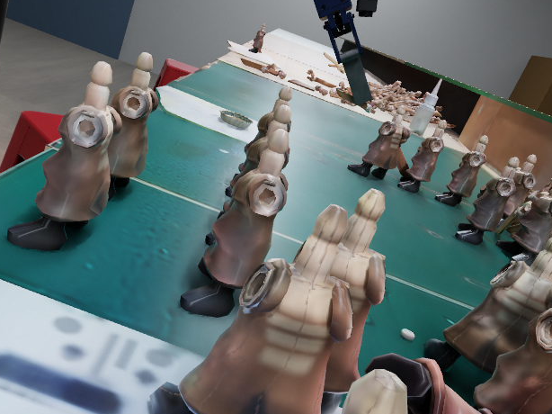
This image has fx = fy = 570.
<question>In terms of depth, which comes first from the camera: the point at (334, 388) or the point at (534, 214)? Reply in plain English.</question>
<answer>In the comparison between the point at (334, 388) and the point at (534, 214), the closer to the camera is the point at (334, 388).</answer>
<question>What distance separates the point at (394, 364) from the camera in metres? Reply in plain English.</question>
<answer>From where the picture was taken, the point at (394, 364) is about 0.124 metres away.</answer>
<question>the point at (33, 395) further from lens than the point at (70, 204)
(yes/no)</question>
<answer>no</answer>
